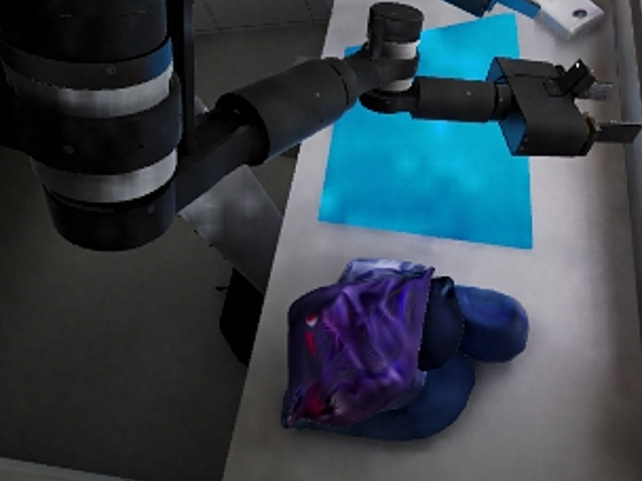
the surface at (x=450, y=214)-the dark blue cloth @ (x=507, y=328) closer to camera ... The dark blue cloth @ (x=507, y=328).
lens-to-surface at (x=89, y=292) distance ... 1913 mm.
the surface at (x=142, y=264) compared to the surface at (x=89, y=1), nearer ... The surface at (x=89, y=1).
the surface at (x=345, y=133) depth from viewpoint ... 884 mm.
